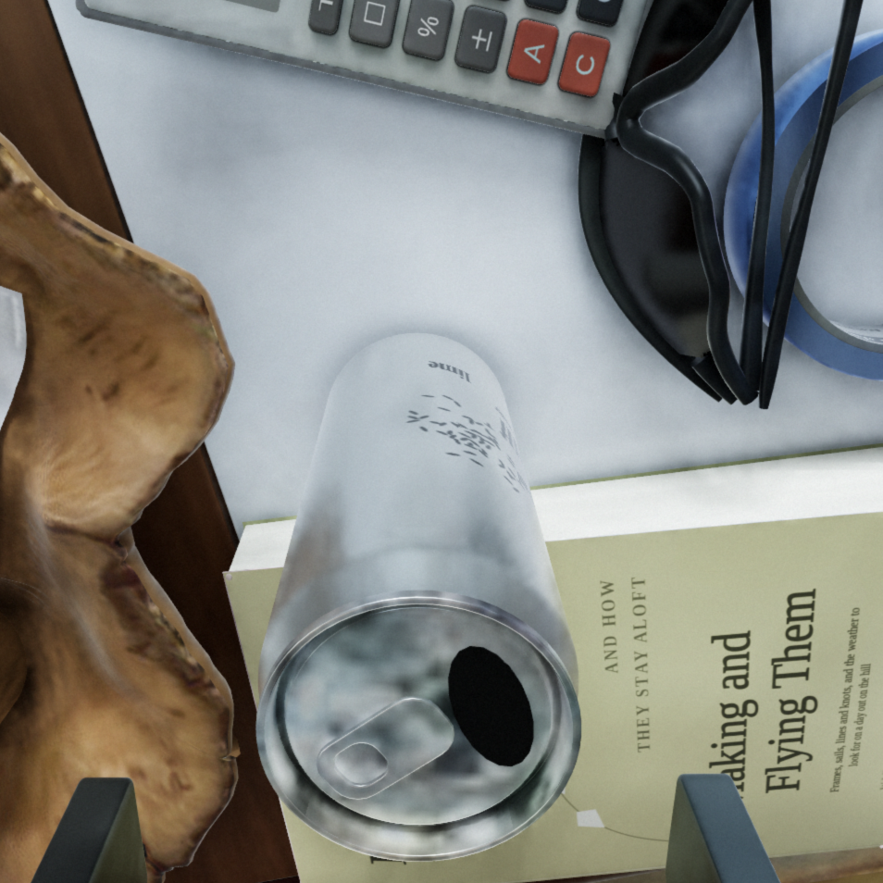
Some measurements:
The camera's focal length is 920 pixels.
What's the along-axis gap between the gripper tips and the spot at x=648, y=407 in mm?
161

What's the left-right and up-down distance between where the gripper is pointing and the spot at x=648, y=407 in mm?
right by 76 and up by 5

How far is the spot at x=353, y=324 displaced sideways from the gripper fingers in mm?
left by 17

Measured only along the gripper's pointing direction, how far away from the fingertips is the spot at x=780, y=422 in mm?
161

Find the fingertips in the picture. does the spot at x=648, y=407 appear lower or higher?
higher

